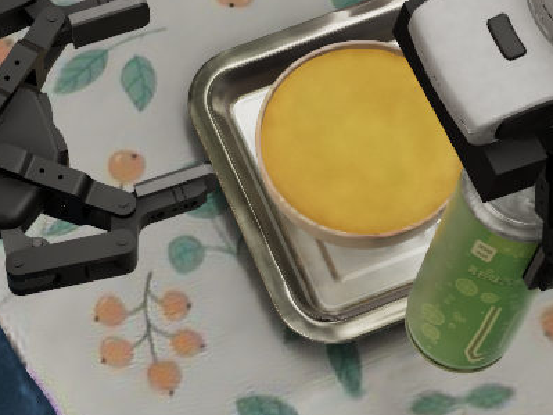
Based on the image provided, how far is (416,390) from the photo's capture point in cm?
170.6

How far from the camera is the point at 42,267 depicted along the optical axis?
4.714ft

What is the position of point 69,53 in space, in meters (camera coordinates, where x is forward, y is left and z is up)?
(1.788, 0.115, 0.086)

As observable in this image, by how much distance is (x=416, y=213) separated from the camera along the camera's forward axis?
1.70 m

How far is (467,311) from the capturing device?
154.1cm

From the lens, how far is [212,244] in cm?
174.1

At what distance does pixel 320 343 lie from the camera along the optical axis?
1.72 meters

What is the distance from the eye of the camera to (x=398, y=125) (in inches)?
67.73

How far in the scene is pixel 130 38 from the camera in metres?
1.79

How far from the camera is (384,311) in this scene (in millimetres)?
1706

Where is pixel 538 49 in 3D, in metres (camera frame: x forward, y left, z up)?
(1.329, -0.109, 0.066)
